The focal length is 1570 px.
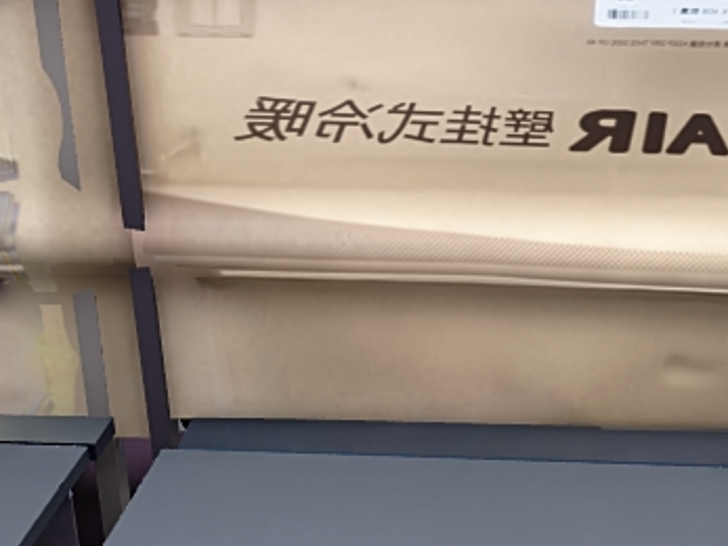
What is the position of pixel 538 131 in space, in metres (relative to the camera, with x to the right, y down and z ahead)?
(0.135, -0.110, 1.210)

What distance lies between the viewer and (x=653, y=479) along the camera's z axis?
121.3 cm

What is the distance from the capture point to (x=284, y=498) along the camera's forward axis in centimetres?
122.0

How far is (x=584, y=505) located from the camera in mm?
1184

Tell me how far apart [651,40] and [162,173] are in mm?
402

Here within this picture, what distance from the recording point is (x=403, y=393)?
4.320 ft

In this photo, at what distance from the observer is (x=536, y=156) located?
3.997 feet

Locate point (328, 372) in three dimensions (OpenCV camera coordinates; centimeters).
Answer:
(-2.9, 8.4, 132.0)

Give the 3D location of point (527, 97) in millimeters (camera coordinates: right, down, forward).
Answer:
(126, -135, 1201)

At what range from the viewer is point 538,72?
1.19 meters

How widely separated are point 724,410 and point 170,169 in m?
0.49

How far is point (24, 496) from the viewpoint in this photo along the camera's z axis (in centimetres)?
124.8

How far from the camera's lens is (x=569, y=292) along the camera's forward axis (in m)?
1.25

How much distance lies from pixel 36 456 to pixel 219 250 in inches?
8.95

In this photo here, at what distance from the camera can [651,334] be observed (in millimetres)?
1256

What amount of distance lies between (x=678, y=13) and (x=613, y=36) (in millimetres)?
51
